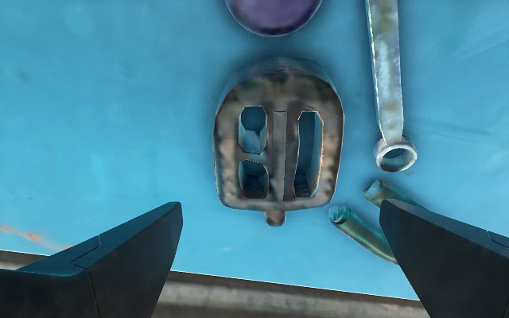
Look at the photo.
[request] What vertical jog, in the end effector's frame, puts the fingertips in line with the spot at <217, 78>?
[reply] The gripper's vertical error to the spot at <217, 78>, expressed in its own frame, is 4.9 cm up.
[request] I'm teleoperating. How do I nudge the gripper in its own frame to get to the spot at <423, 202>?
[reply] Using the gripper's own axes, the move from the fingertips to the spot at <423, 202> is 10.2 cm right, 3.1 cm down and 7.3 cm forward.
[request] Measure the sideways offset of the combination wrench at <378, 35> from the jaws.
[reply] Roughly 4.0 cm right for the combination wrench at <378, 35>.
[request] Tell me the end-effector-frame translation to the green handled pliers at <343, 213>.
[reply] The fingertips will meet the green handled pliers at <343, 213> after a gripper-frame move of 4.8 cm right, 3.7 cm down and 6.8 cm forward.
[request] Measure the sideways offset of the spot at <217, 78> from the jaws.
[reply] Roughly 2.8 cm left for the spot at <217, 78>.
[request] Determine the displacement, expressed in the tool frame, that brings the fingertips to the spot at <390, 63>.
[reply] Measured from the fingertips in the gripper's frame, the spot at <390, 63> lies 4.8 cm right, 5.6 cm up and 3.0 cm forward.
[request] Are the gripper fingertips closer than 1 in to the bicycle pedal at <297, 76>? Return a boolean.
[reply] False
